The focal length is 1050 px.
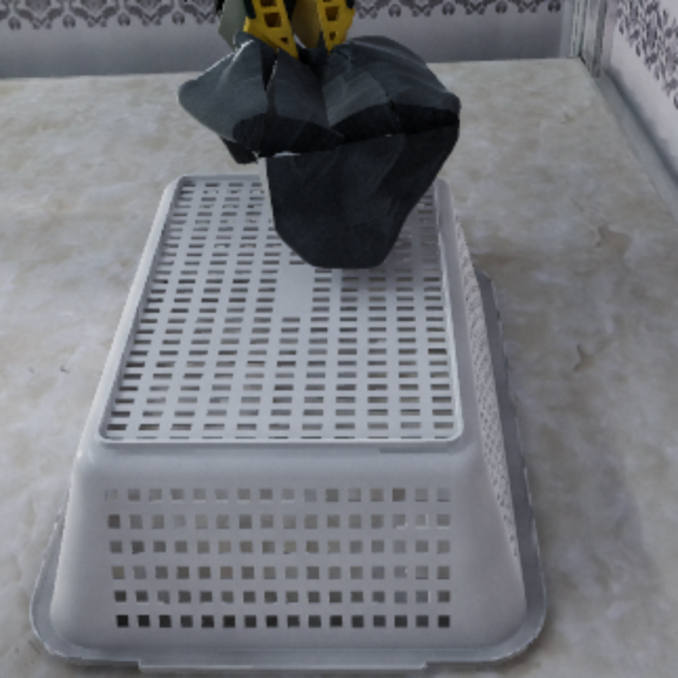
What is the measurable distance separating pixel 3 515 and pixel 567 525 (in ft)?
1.048

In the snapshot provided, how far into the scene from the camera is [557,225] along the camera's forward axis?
2.751 ft

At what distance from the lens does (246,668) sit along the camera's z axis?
1.715ft

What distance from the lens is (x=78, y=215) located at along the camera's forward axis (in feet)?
2.864

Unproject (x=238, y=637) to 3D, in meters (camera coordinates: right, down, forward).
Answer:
(-0.049, 0.145, 0.533)

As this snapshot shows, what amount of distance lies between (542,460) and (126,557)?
254mm

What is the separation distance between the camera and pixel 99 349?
28.74 inches

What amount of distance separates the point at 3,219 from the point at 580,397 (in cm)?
49.6

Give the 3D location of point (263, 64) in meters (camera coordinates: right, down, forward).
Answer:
(-0.044, -0.162, 0.603)

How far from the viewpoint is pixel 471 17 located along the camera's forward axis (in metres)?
1.130

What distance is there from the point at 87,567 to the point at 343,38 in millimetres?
340

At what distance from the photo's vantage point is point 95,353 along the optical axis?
0.727 meters

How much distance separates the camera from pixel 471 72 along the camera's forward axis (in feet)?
3.544

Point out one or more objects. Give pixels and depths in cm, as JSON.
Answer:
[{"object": "white plastic basket", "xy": [85, 603], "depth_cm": 53.0}]

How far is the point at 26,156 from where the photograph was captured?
3.146 feet
